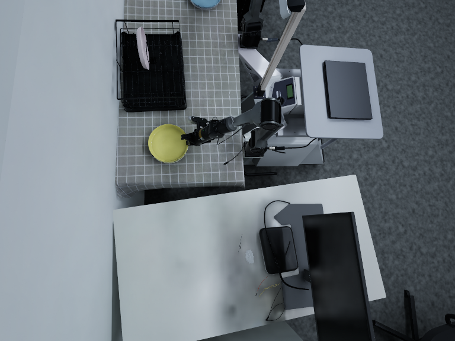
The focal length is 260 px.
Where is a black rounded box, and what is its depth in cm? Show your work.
Location: (281, 242)
Edge pixels: (278, 226), (289, 271)
Apparent span = √((289 − 278)² + (271 − 226)²) = 46 px
Physical span ≈ 20.1 cm
Depth = focal length × physical span ÷ apparent span = 260 × 20.1 ÷ 46 = 113.6 cm
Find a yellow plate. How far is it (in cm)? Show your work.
Location: (161, 141)
Edge pixels: (163, 125), (171, 161)
Apparent span = √((171 − 163)² + (161 − 125)²) = 37 px
Physical span ≈ 18.0 cm
Depth = focal length × physical span ÷ apparent span = 260 × 18.0 ÷ 37 = 126.5 cm
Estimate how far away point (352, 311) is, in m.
0.787
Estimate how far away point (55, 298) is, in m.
0.680
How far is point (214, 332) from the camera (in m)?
1.120
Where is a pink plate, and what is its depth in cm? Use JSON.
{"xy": [142, 44], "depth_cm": 127.1}
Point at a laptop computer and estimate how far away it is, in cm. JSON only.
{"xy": [350, 94], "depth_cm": 135.0}
